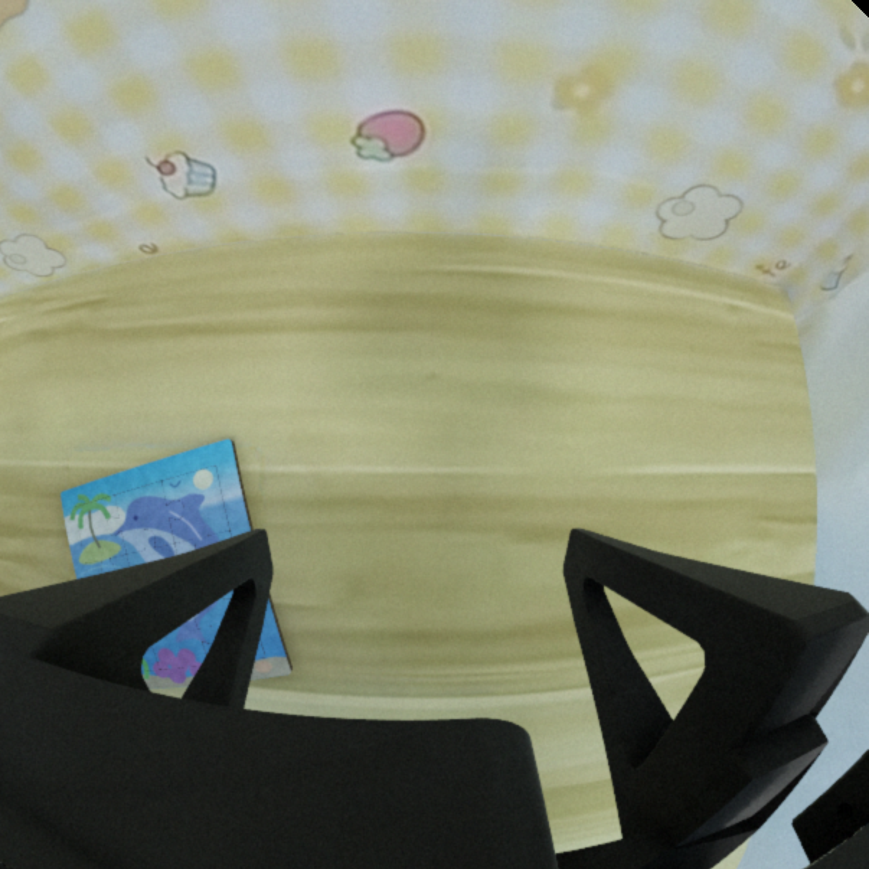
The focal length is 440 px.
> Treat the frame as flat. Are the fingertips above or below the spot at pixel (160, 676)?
above
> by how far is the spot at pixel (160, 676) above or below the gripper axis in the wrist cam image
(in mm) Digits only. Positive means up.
-157
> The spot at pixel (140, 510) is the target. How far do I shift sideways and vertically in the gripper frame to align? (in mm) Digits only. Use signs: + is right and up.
-173, -58
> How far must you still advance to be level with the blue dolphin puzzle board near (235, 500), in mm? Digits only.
122
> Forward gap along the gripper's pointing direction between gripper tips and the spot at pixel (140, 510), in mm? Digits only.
118
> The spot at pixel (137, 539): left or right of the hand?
left
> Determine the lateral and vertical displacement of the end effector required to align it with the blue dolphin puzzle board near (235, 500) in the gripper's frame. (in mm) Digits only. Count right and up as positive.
-104, -50
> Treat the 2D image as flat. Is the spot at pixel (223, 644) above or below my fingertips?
below
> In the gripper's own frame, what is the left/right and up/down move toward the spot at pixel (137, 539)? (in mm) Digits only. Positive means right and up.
-176, -74
